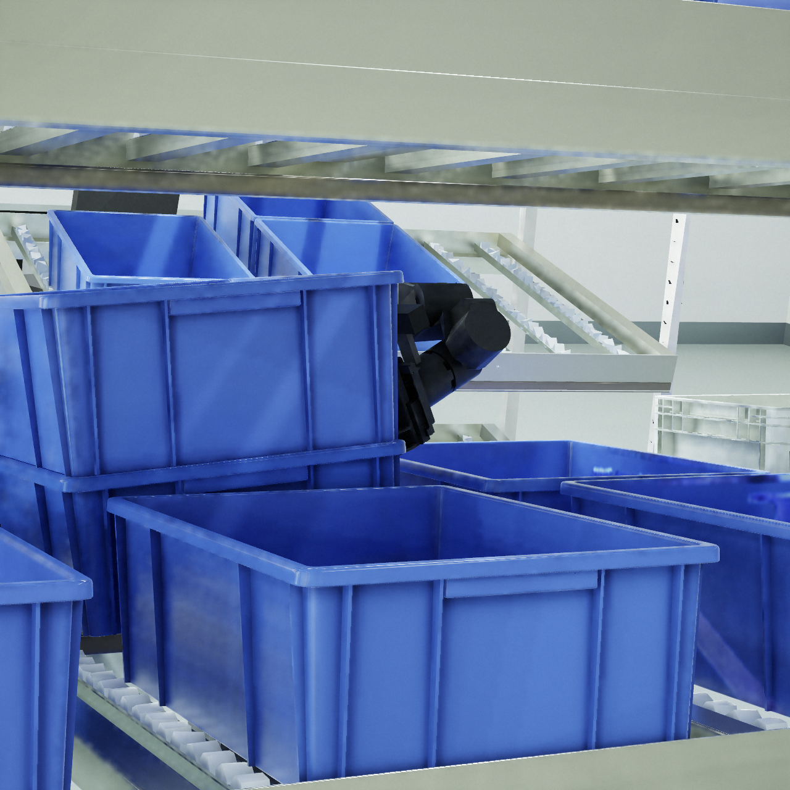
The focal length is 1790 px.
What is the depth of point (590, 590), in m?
1.394
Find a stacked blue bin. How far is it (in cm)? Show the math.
Pixel: (300, 349)
Edge pixels: (196, 281), (208, 462)
Apparent span = √((208 − 196)² + (462 − 281)²) = 181 px
Actual span ≈ 18.0 cm
Depth = focal length × actual span / apparent span = 1790 × 18.0 / 181 = 178.0 cm
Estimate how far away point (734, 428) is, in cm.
242.7
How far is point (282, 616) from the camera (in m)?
1.342
